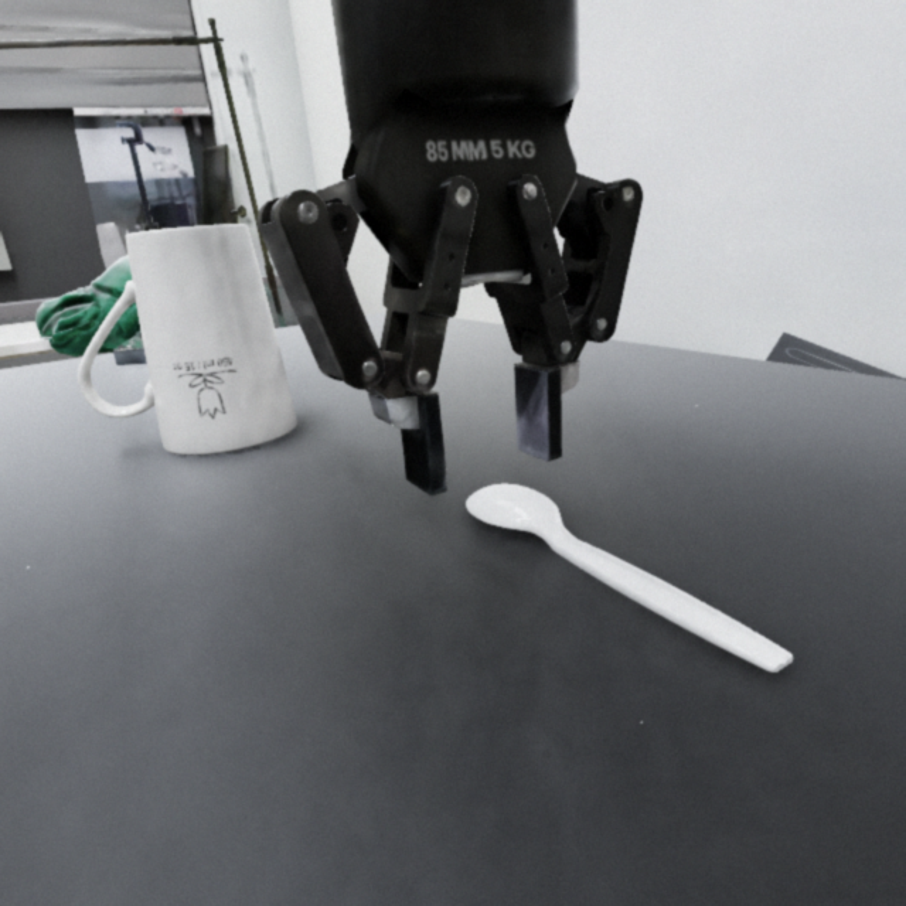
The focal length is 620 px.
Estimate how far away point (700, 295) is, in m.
1.028
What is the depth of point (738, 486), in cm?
26.3
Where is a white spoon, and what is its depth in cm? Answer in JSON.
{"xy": [653, 595], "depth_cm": 19.1}
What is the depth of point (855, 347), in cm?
81.6
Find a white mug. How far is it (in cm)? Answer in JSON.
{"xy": [183, 336], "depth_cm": 35.1}
